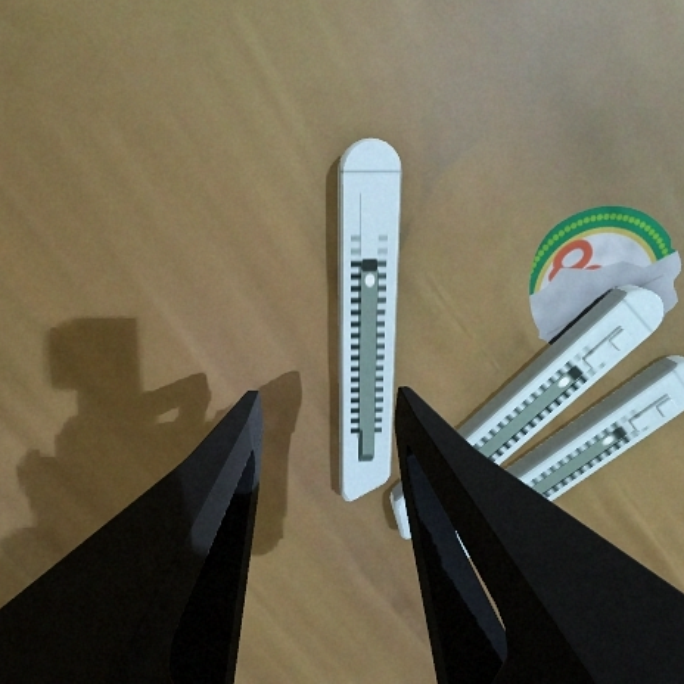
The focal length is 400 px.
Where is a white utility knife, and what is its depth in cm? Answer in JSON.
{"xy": [372, 363], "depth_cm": 16.3}
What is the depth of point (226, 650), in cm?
7.5
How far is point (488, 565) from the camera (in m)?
0.05
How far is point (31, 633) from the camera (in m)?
0.04
